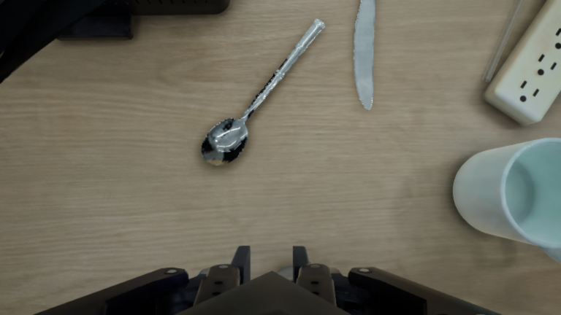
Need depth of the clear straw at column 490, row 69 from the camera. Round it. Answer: 37 cm
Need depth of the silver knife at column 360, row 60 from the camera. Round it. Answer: 37 cm
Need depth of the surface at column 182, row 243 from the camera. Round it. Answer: 36 cm
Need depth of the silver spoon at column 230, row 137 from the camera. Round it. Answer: 37 cm
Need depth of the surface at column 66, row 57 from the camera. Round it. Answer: 38 cm
